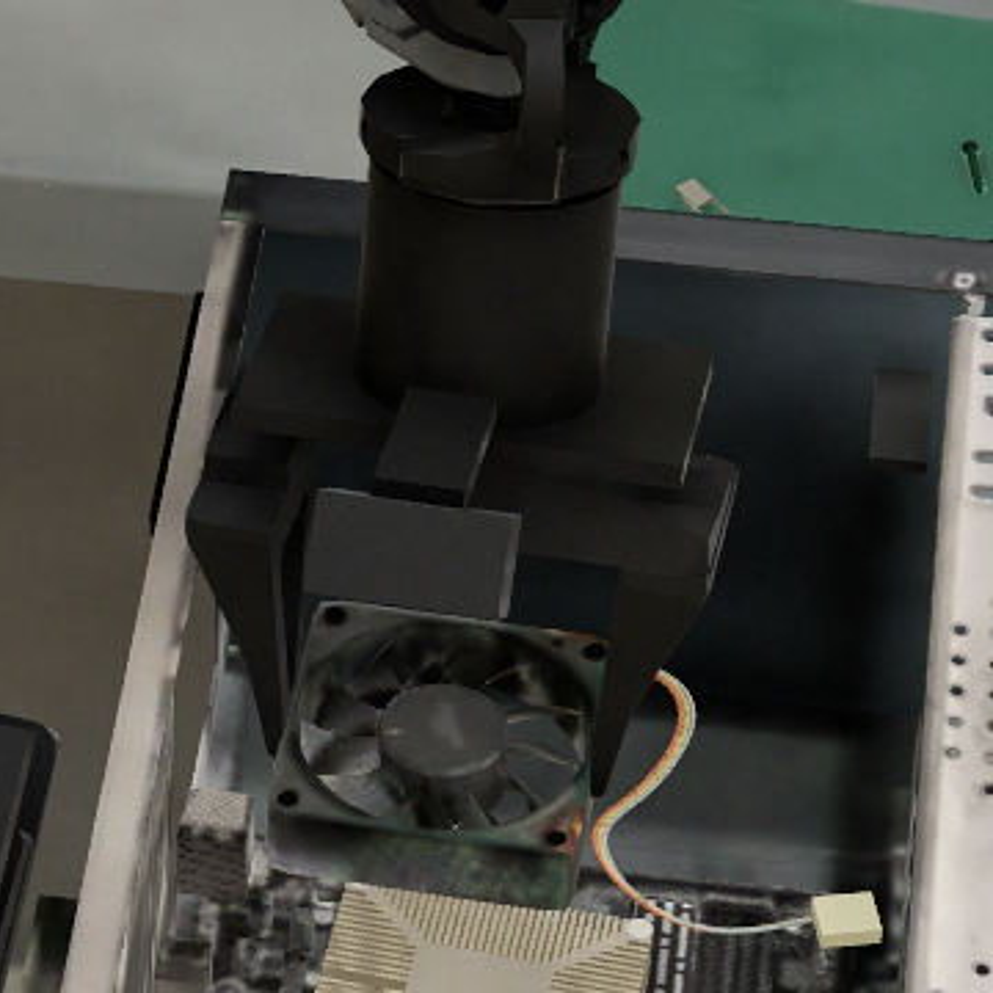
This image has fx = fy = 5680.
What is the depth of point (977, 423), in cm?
137.3
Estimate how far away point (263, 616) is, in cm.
130.2
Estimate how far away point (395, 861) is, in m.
1.318
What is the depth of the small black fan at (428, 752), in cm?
132.3
